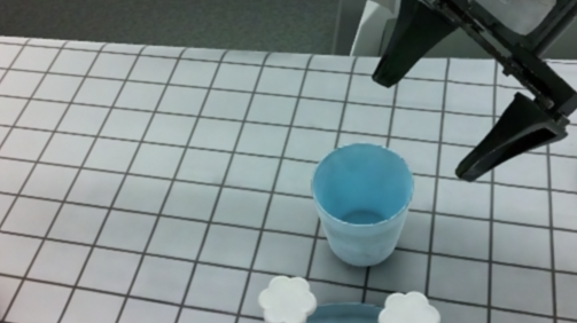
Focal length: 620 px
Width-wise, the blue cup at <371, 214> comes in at 0.072 m.
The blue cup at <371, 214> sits 0.531 m from the camera.
